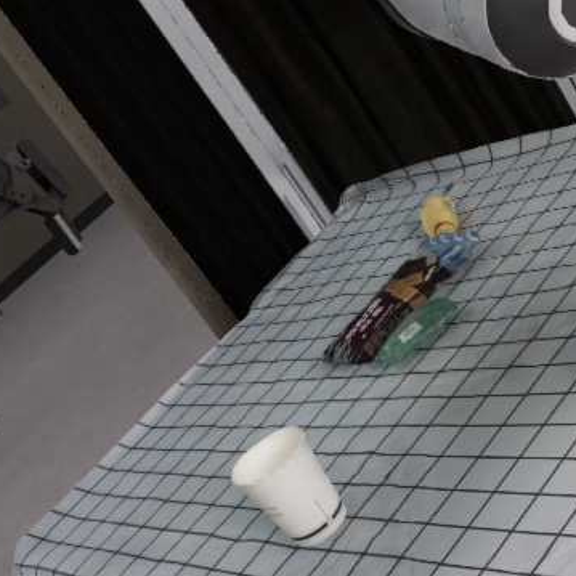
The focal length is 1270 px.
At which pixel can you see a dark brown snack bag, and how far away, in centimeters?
(409, 278), 136.6 centimeters

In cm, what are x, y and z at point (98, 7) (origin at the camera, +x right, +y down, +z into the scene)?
(-29.5, -43.9, 199.0)

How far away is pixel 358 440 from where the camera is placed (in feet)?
3.91

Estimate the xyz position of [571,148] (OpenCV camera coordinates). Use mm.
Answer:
(333, -164, 1471)

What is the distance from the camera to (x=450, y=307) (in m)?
1.27

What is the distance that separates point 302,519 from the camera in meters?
1.07

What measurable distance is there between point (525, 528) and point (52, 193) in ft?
1.59

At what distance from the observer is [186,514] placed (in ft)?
4.23

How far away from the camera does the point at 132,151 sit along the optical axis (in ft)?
7.45

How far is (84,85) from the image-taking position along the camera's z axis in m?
2.23

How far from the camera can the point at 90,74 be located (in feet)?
7.14

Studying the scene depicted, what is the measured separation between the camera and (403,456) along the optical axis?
43.80 inches

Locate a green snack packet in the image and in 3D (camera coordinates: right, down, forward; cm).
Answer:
(405, 331), at (11.9, 4.4, 128.0)

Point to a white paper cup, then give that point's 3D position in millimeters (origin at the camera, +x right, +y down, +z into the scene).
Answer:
(308, 511), at (18, 187, 1064)
